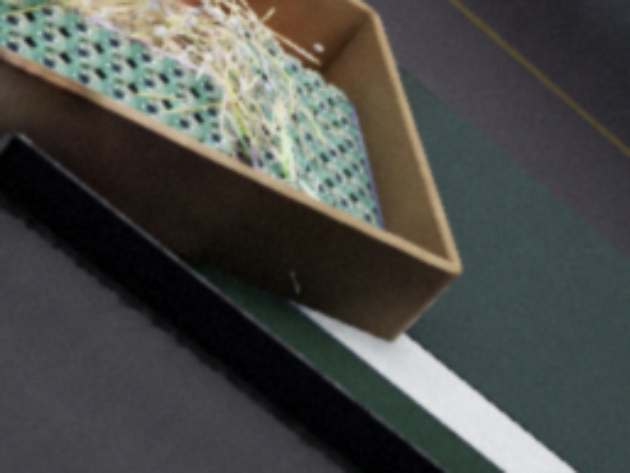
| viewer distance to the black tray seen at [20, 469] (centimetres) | 48.8 |
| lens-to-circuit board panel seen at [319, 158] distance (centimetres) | 72.9 |
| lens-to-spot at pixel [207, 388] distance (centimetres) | 58.6 |
